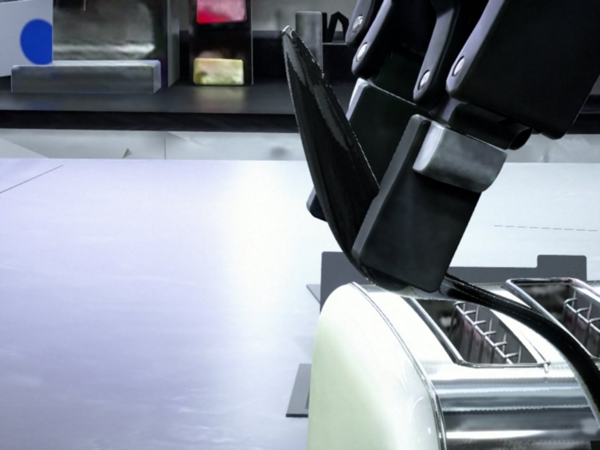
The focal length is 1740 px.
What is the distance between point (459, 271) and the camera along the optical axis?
1.286 metres

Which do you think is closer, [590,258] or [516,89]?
[516,89]

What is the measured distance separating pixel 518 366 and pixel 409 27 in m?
0.235

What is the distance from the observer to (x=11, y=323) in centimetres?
140.4

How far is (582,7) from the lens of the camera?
364 mm

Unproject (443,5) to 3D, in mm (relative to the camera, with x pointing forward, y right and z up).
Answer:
(397, 33, 50)

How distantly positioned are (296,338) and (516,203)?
624 millimetres

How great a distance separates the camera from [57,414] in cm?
116.5

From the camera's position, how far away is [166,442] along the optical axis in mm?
1108

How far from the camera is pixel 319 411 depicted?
0.778 metres

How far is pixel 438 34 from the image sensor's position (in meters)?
0.396

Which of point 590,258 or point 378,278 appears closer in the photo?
point 378,278

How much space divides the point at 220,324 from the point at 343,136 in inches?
39.41

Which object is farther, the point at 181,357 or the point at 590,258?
the point at 590,258

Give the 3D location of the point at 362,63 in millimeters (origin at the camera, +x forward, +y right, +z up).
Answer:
(452, 16, 42)

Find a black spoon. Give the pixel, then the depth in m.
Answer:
(335,178), 0.413 m

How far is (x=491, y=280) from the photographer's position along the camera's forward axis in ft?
4.209

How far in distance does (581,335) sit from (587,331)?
29mm
